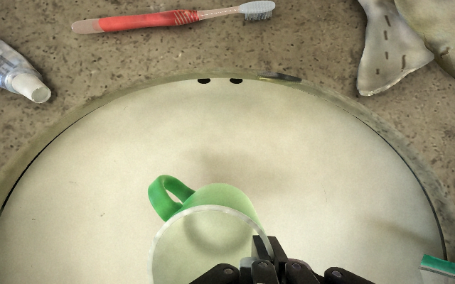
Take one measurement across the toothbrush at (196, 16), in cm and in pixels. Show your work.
True size: about 18.5 cm
Edge pixels: (73, 30), (274, 8)
Size in pixels = sqrt((274 - 73)^2 + (30 - 8)^2) = 202 px
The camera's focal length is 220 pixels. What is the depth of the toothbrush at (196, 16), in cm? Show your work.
Depth = focal length * true size / size in pixels = 220 * 18.5 / 202 = 20.1 cm
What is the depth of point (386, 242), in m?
0.26
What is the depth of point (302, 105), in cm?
25.8
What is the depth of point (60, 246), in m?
0.26
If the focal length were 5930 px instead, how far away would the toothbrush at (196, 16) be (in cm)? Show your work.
Depth = focal length * true size / size in pixels = 5930 * 18.5 / 202 = 543.1 cm
